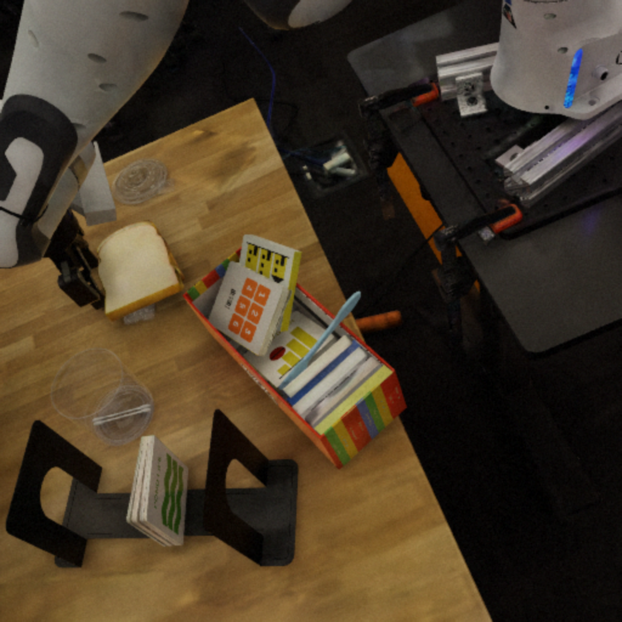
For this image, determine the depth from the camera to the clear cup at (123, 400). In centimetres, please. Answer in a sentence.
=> Looking through the camera, the clear cup at (123, 400) is about 80.6 cm away.
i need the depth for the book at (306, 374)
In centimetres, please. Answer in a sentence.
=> The camera depth at the book at (306, 374) is 74.1 cm.
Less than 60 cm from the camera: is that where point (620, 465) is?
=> Nope.
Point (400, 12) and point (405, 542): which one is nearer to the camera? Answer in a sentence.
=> Out of point (400, 12) and point (405, 542), closest to the camera is point (405, 542).
